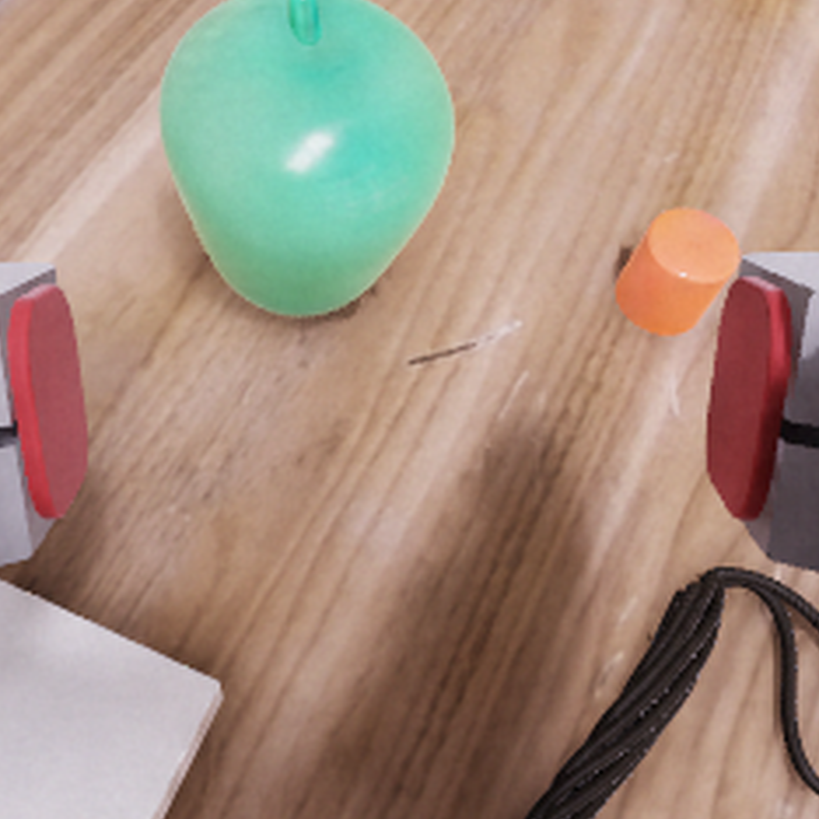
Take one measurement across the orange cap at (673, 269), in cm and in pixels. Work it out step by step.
Actual size ~ 2.6 cm
Opposite edges: (637, 245), (714, 297)
Size in pixels = sqrt((714 - 637)**2 + (297 - 245)**2) = 93 px
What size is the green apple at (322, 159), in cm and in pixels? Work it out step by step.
Actual size ~ 6.7 cm
Opposite edges: (191, 28), (405, 242)
Size in pixels = sqrt((405 - 191)**2 + (242 - 28)**2) = 303 px
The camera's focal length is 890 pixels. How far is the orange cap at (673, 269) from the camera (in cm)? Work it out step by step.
Distance = focal length * actual size / size in pixels = 890 * 2.6 / 93 = 24.9 cm
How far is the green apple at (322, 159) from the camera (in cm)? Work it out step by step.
Distance = focal length * actual size / size in pixels = 890 * 6.7 / 303 = 19.7 cm
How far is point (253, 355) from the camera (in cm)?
24.8
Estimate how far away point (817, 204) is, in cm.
29.2
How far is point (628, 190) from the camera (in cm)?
28.7
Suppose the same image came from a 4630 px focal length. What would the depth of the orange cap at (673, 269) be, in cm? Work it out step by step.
Distance = focal length * actual size / size in pixels = 4630 * 2.6 / 93 = 129.4 cm
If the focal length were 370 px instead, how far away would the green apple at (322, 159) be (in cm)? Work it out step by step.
Distance = focal length * actual size / size in pixels = 370 * 6.7 / 303 = 8.2 cm
